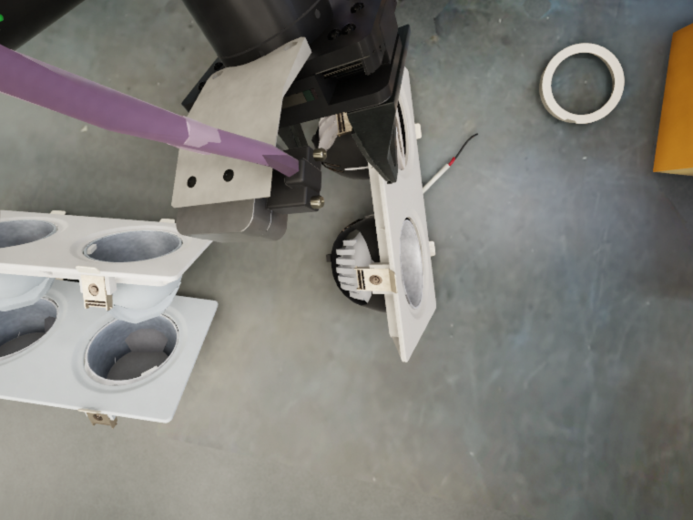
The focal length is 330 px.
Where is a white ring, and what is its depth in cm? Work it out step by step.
Location: (545, 94)
Edges: (551, 114), (612, 53)
Size in pixels = √((612 - 551)² + (114 - 53)²) = 86 px
Real size ≈ 8.9 cm
Depth = focal length × real size / size in pixels = 330 × 8.9 / 86 = 34.2 cm
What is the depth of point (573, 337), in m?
0.377
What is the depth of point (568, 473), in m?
0.385
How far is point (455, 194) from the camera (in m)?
0.375
